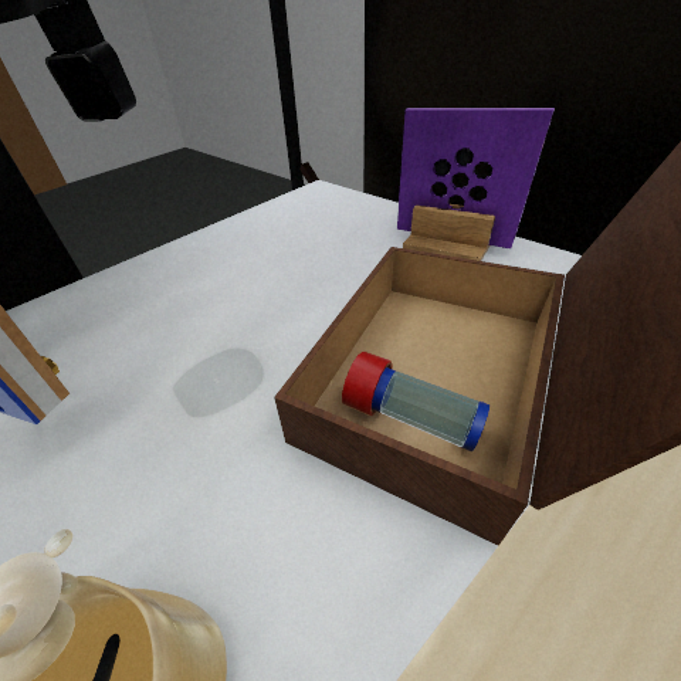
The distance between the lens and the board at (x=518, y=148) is 32.4 centimeters.
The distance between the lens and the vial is 22.7 centimeters.
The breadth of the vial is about 2.9 centimeters.
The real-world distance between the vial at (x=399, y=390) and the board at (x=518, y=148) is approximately 26.3 centimeters.
